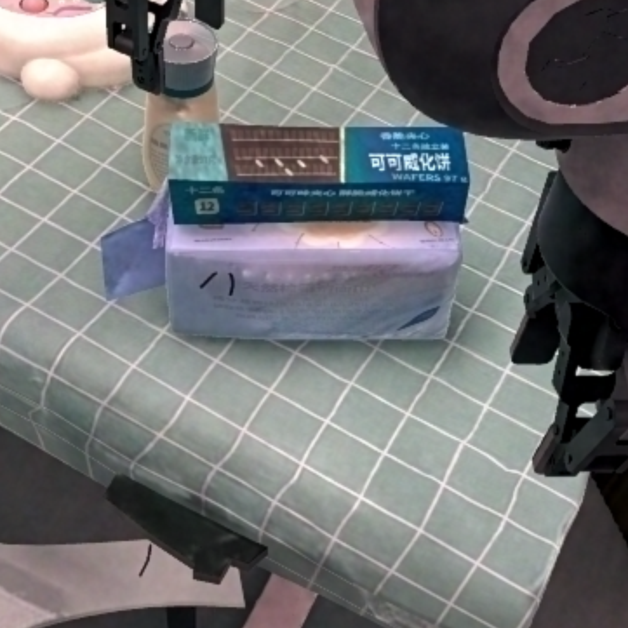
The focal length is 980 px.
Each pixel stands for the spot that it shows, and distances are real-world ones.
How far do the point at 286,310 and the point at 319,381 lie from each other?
6.2cm

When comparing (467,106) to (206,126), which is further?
(206,126)

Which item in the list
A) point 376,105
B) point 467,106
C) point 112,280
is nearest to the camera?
point 467,106

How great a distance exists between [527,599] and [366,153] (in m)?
0.32

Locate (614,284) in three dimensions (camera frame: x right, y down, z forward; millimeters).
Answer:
(111, -11, 361)

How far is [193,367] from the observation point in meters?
0.73

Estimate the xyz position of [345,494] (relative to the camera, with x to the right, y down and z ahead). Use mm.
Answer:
(22, 127, 685)

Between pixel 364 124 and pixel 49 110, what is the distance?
10.99 inches

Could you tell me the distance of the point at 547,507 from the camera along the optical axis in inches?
27.01

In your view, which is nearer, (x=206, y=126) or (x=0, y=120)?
(x=206, y=126)

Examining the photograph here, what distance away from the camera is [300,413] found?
71.7 cm

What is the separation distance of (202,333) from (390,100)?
32.8 centimetres

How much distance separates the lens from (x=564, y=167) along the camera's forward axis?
34.8cm

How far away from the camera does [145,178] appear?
2.784 feet

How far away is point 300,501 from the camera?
2.265 ft

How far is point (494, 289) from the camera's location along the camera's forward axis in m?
0.81

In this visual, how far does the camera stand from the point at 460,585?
664 mm
